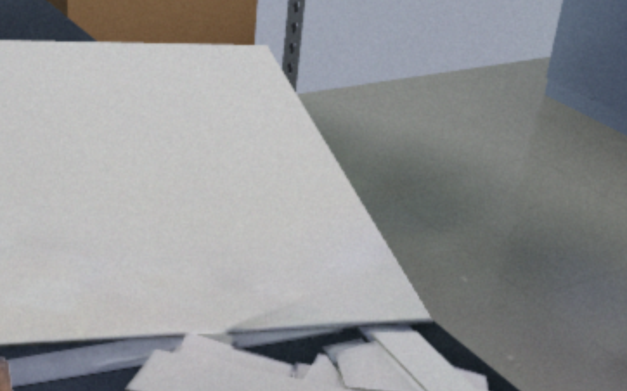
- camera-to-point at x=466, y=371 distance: 2 ft
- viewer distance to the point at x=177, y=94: 4 ft
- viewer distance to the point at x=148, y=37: 6 ft
